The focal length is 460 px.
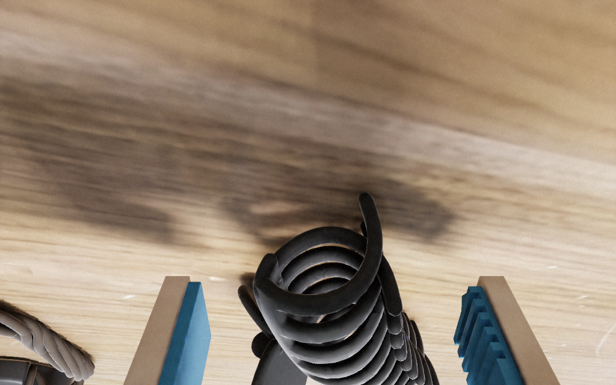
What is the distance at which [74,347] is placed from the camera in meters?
0.220

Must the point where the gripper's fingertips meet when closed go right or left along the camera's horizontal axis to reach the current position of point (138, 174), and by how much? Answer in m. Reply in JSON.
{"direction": "left", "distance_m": 0.046}

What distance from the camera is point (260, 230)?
0.418ft

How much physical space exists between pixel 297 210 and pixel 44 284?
104 mm

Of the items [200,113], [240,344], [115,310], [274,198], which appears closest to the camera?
[200,113]

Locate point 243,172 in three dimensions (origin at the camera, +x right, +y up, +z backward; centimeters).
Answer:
(-1.5, 0.5, -10.5)

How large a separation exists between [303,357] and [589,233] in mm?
87

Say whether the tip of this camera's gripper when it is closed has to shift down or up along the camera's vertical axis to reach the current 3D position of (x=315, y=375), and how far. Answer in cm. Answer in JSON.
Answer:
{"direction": "down", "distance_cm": 2.2}

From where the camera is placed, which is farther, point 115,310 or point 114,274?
point 115,310

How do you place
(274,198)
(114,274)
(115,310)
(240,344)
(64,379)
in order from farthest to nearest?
(64,379), (240,344), (115,310), (114,274), (274,198)

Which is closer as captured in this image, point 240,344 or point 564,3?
point 564,3

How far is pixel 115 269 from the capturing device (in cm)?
15.0

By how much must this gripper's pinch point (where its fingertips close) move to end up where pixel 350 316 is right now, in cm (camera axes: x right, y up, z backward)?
(0.3, 0.1, 1.1)

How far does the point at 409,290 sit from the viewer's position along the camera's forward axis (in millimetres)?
163

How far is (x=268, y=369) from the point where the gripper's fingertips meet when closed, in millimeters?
32

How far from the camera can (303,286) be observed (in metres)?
0.137

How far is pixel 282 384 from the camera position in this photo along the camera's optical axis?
14.2cm

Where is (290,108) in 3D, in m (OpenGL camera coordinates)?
(-0.003, 0.016, -0.088)

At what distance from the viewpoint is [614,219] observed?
0.400 feet

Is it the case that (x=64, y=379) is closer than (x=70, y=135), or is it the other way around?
(x=70, y=135)

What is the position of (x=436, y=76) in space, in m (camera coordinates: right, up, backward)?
(0.023, 0.021, -0.081)

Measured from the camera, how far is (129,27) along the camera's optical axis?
0.073 metres

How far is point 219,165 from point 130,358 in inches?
7.26

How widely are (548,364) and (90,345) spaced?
208 millimetres

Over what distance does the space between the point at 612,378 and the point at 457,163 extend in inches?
10.17

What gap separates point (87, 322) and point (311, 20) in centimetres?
17.5

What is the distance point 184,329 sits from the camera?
9.8 centimetres
